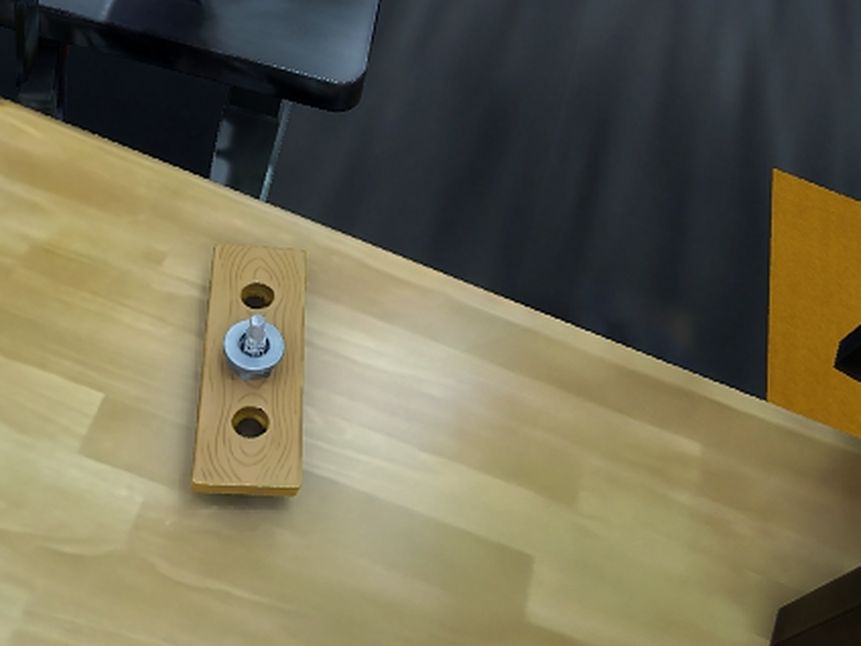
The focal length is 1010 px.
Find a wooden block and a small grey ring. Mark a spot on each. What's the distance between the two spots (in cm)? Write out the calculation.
Wooden block: pixel (238, 269), depth: about 43.7 cm
Small grey ring: pixel (238, 362), depth: about 39.4 cm
Difference in the image plane: about 3.6 cm
Depth difference = 43.7 - 39.4 = 4.3 cm
Straight-line distance = sqrt(difference in the image plane^2 + depth difference^2) = sqrt(3.6^2 + 4.3^2) = 5.6 cm
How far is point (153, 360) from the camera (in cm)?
42.2
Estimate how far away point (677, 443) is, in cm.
46.6
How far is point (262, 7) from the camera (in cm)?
55.2
